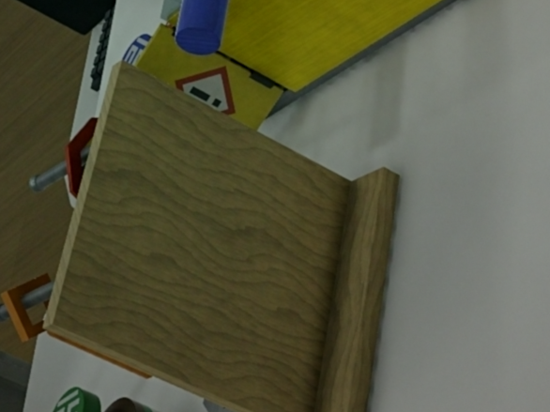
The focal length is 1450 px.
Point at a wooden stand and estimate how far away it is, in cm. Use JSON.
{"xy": [154, 254], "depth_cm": 57.7}
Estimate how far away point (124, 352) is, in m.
0.555
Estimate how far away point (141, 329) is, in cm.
56.2
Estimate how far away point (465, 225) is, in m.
0.580
